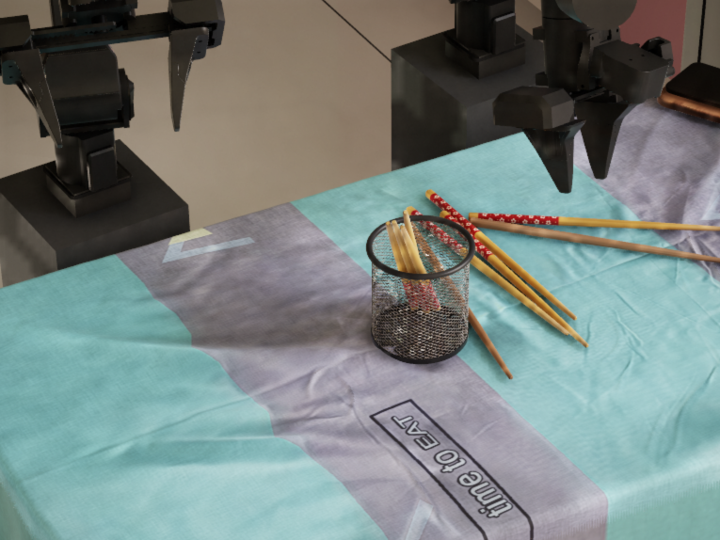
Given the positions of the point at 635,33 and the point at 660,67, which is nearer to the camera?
the point at 660,67

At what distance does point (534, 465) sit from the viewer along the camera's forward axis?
195.0cm

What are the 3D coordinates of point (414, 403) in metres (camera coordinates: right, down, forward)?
(0.046, 0.112, 2.017)

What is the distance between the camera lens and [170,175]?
11.888ft

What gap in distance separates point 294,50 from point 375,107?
0.221m

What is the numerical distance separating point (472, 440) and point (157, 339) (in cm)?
30.3

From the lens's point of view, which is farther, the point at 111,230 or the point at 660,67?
the point at 111,230

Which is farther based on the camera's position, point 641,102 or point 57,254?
point 57,254

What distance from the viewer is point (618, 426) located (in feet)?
6.527

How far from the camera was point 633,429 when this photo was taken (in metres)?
1.986

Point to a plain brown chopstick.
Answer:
[481, 331]

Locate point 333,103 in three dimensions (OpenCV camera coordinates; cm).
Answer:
(-4.2, -26.4, 378.8)

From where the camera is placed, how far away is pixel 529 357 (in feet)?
6.779

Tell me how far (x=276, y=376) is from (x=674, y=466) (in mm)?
349

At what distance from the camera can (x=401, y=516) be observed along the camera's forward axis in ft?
6.237

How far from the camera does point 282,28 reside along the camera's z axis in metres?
3.977

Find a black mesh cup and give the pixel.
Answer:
[412, 341]

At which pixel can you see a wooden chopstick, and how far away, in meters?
[413, 250], 1.947 meters

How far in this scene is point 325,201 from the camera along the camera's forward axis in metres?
2.268

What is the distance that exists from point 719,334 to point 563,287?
14.9cm
